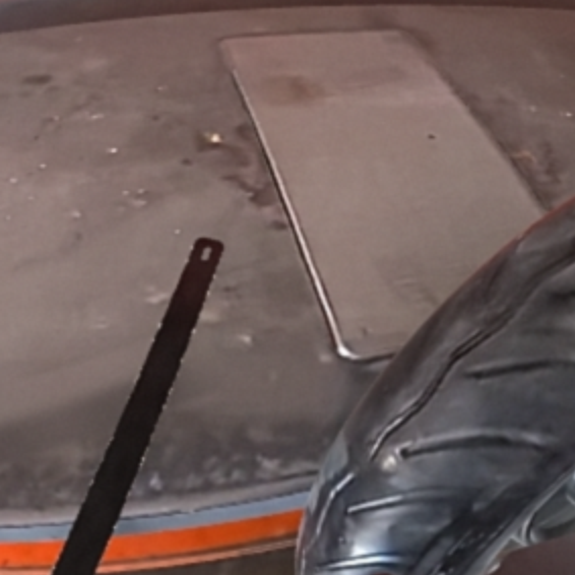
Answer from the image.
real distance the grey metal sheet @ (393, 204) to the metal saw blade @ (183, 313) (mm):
196
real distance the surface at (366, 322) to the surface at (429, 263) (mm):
78
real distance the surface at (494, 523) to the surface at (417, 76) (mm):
486
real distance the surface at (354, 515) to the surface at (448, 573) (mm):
54
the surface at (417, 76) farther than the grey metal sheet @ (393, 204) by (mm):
120
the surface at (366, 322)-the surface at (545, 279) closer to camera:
surface at (545, 279)
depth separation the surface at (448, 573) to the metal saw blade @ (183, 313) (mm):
145
